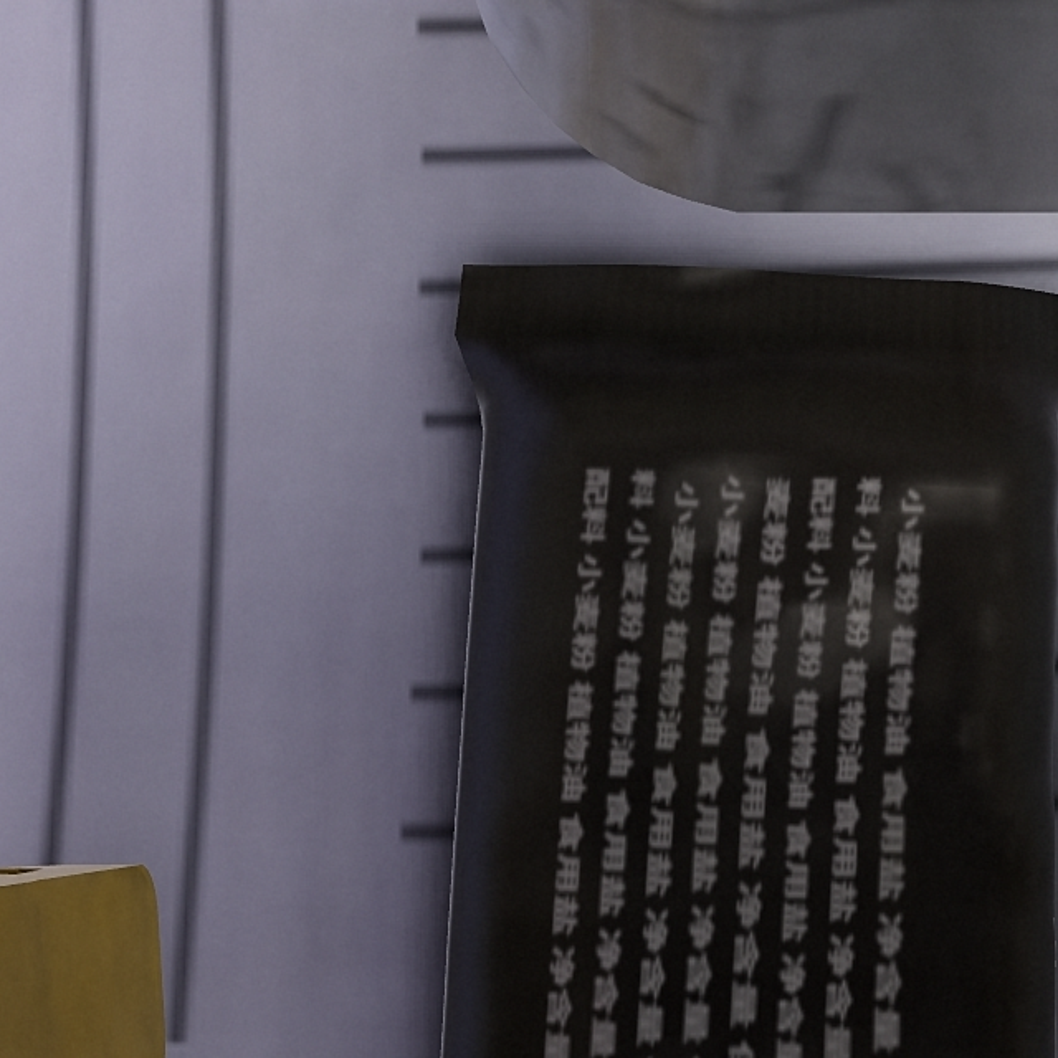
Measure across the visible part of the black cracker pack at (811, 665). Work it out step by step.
True size ~ 5.1 cm
Edges: (466, 659), (1054, 670)
Size in the image = sqrt((1054 - 466)**2 + (670 - 659)**2) = 588 px
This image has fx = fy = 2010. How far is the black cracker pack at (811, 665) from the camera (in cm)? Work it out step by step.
Distance = focal length * true size / size in the image = 2010 * 5.1 / 588 = 17.4 cm
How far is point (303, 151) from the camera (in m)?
0.20
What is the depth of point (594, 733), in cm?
17.5
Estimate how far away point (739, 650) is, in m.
0.18
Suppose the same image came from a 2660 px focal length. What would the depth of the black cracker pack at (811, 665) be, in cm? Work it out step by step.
Distance = focal length * true size / size in the image = 2660 * 5.1 / 588 = 23.1 cm
